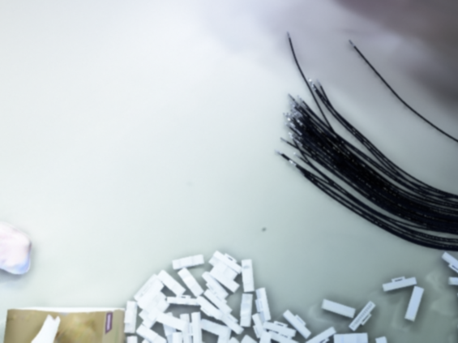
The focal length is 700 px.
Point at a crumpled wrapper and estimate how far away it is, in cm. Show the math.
Position in the image: (17, 247)
Edges: (5, 269), (13, 226)
Apparent size = sqrt((13 - 5)^2 + (269 - 226)^2) = 44 px
Real size ≈ 4.5 cm
Distance from the camera = focal length * real size / apparent size = 700 * 4.5 / 44 = 71.6 cm
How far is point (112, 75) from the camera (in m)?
0.70
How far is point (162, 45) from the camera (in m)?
0.70
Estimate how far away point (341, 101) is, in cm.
64.2
